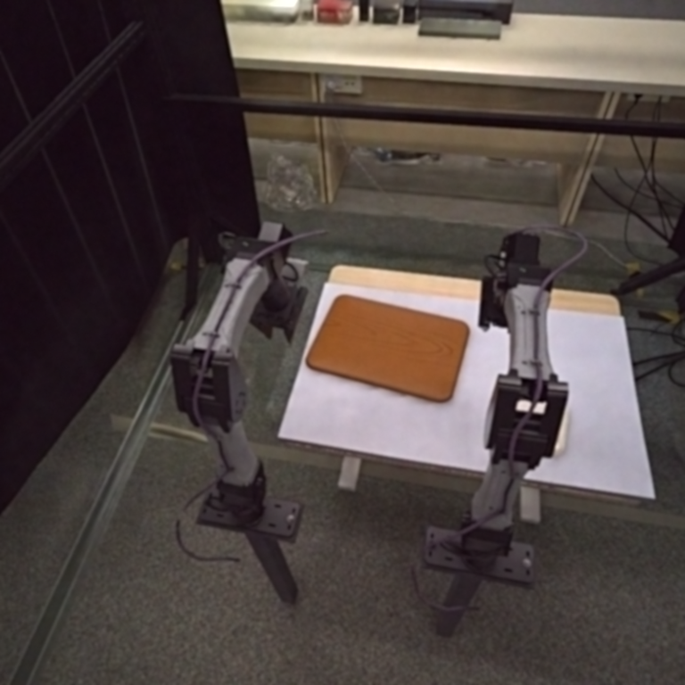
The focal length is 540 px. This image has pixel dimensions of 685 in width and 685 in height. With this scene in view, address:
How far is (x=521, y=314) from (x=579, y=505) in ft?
4.04

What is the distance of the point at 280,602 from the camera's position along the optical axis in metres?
1.62

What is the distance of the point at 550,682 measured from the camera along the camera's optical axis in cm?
145.8

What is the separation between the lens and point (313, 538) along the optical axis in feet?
5.68

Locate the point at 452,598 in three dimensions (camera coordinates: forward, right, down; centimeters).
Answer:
(121.4, 24.9, 58.0)

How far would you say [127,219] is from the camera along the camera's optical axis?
208.9 cm

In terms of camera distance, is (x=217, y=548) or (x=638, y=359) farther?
(x=638, y=359)

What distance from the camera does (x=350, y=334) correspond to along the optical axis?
138.3cm

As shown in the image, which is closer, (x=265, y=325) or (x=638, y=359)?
(x=265, y=325)

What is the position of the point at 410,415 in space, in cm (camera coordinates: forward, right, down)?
(124.5, 15.8, 16.9)

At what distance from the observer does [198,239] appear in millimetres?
2314

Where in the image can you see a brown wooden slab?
(424,351)

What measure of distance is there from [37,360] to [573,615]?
1840 millimetres

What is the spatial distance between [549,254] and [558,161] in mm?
412

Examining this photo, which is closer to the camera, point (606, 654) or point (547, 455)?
point (547, 455)

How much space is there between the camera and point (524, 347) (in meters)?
0.76

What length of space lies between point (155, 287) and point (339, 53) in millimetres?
1289

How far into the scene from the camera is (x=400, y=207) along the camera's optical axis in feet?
9.05
